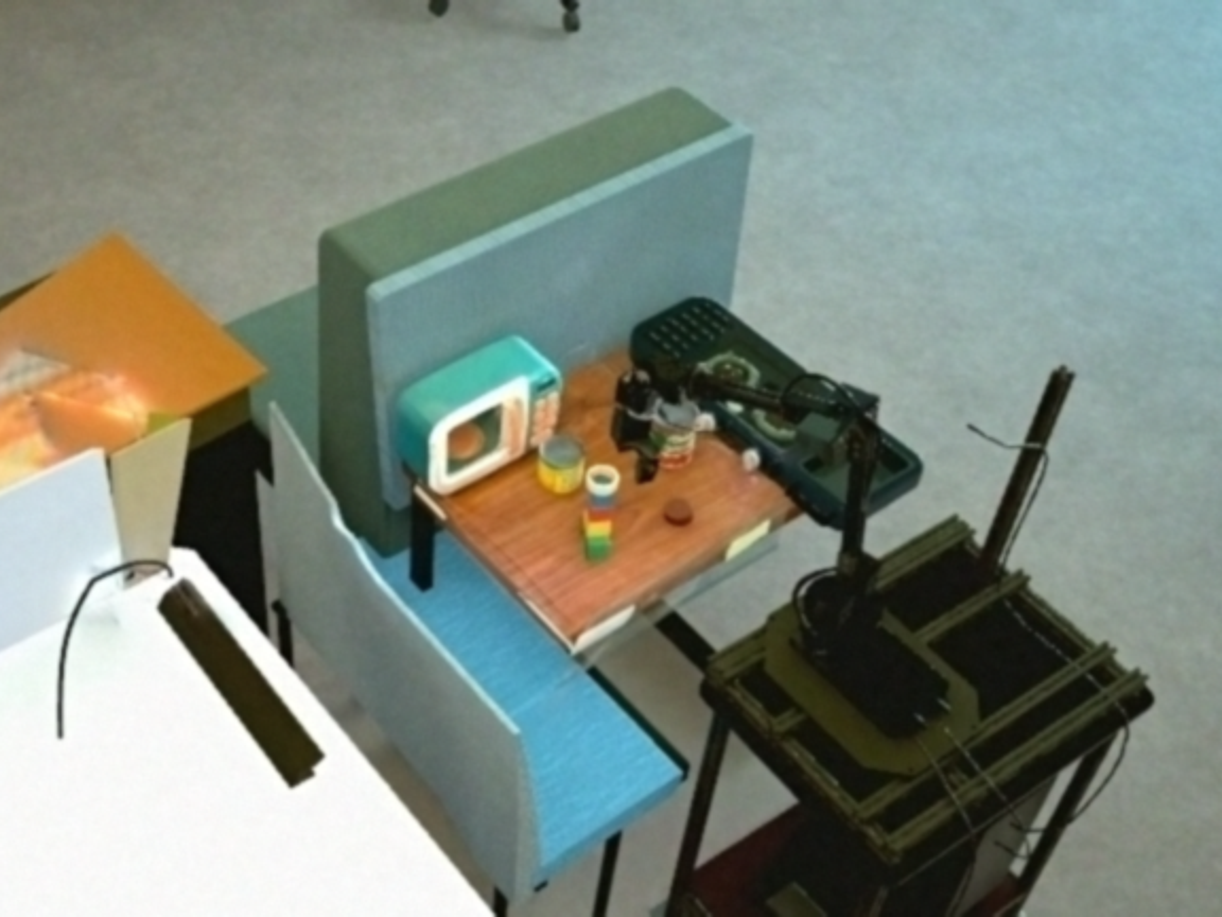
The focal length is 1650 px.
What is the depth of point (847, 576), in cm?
202.0
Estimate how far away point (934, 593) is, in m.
2.273
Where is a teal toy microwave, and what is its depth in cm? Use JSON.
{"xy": [463, 444], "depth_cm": 229.1}
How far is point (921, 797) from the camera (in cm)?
204.4
